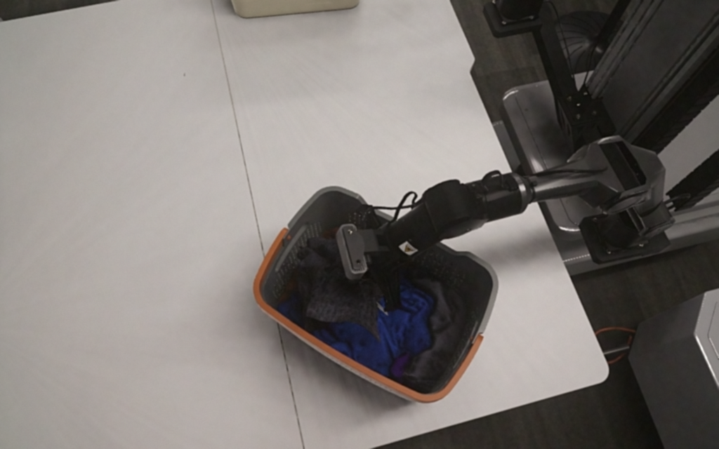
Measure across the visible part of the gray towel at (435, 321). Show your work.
Physical size: about 20.6 cm
Endpoints: (435, 274), (435, 383)
Size in pixels = 383 - 274 = 109 px
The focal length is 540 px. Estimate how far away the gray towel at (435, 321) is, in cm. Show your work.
Depth = focal length * physical size / size in pixels = 540 * 20.6 / 109 = 102.1 cm
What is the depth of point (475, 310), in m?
1.012
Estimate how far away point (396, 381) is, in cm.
100.2
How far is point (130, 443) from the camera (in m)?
0.987
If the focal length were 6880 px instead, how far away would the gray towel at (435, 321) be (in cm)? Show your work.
Depth = focal length * physical size / size in pixels = 6880 * 20.6 / 109 = 1300.3 cm
